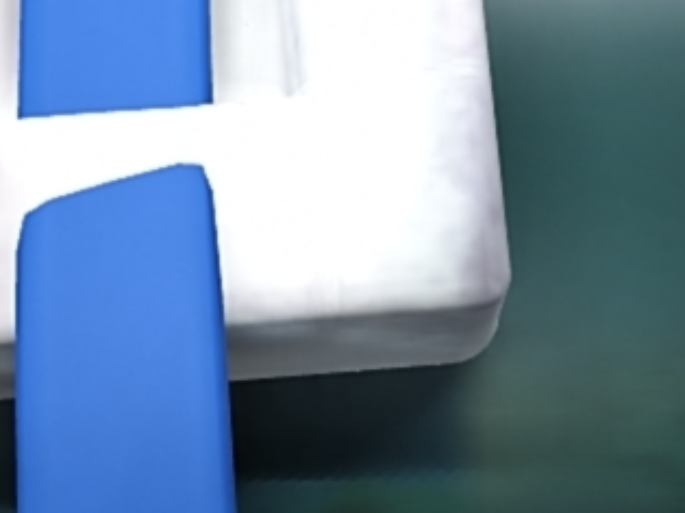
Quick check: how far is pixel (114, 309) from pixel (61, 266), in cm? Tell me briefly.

The distance of pixel (114, 309) from pixel (61, 266) is about 0.7 centimeters.

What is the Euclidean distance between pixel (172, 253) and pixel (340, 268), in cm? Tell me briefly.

The real-world distance between pixel (172, 253) and pixel (340, 268) is approximately 1.6 centimeters.

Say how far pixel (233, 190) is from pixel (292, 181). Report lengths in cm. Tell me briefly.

The distance of pixel (233, 190) from pixel (292, 181) is about 0.6 centimeters.

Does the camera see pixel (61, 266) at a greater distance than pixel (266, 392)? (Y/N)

N

